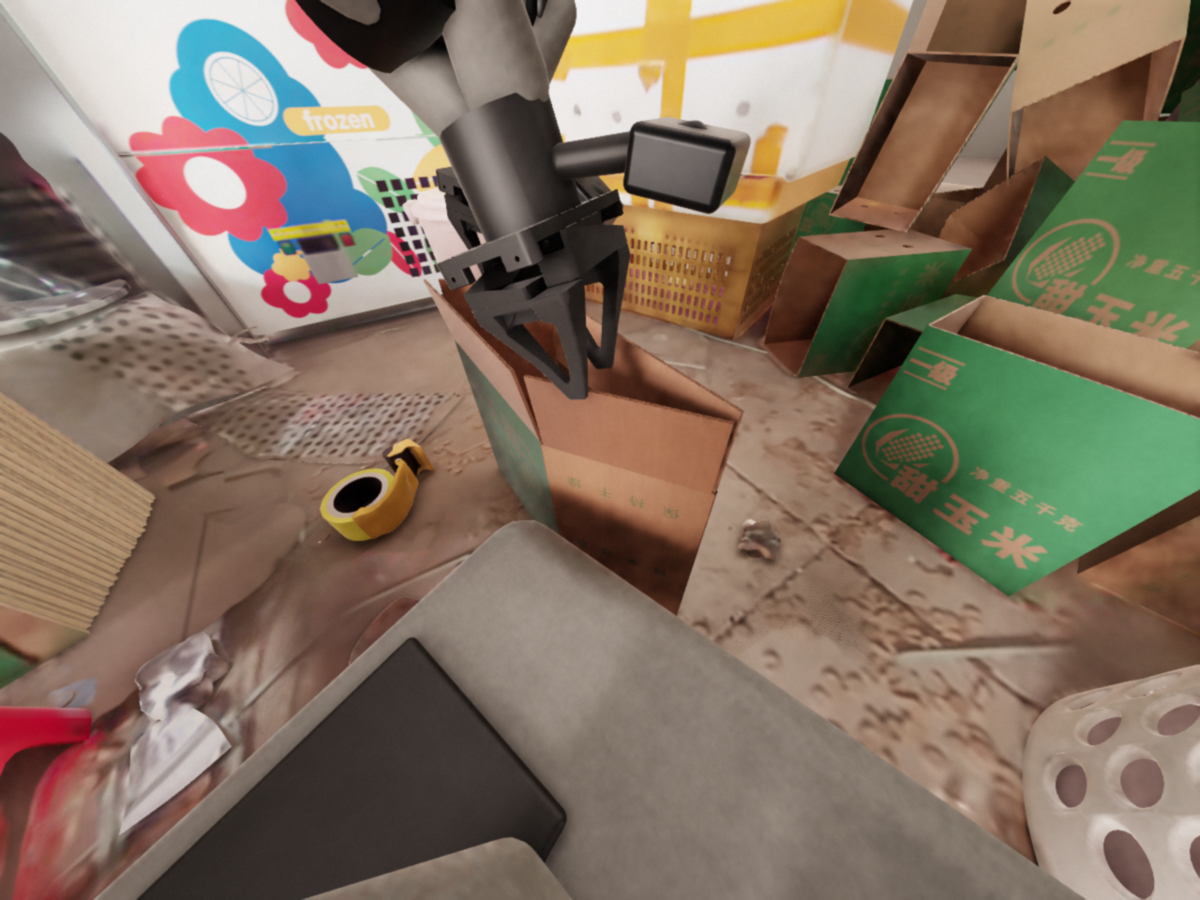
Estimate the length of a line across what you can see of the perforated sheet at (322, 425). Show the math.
Actual size: about 50.0 cm
Opposite edges: (188, 420), (431, 430)
Size in pixels = sqrt((431 - 188)^2 + (430 - 420)^2) = 243 px
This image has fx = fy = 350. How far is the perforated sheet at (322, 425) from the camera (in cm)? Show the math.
Distance = focal length * actual size / size in pixels = 350 * 50.0 / 243 = 72.0 cm
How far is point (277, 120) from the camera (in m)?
0.760
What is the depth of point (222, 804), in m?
0.195
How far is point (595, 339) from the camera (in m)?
0.329
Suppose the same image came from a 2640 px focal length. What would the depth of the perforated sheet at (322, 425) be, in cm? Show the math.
Distance = focal length * actual size / size in pixels = 2640 * 50.0 / 243 = 543.2 cm
